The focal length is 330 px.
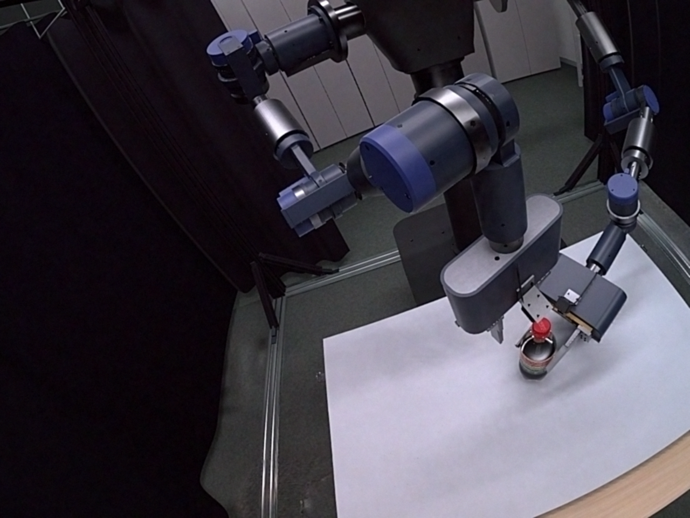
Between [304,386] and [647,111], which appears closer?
[647,111]

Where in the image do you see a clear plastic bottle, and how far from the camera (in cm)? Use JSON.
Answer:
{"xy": [532, 348], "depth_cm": 44.2}

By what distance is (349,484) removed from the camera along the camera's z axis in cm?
51.0

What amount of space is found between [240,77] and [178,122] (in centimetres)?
100.3

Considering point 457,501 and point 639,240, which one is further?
point 639,240

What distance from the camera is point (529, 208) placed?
31.4 centimetres

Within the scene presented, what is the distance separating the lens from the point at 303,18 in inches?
23.62

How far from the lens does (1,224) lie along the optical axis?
0.675 m

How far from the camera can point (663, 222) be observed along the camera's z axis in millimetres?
1184

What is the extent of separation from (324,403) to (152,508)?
2.829ft

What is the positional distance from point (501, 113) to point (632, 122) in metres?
0.597

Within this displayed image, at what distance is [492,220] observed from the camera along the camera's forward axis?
26.4 cm

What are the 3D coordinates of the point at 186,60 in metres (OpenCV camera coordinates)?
(-0.696, -0.874, 1.160)

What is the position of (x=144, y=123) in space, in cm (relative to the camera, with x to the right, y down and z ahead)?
(-88.7, -59.9, 119.1)

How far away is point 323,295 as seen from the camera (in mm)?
1870

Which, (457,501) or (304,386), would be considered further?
(304,386)

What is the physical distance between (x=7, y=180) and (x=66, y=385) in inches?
30.80

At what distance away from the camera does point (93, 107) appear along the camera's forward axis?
1.182 meters
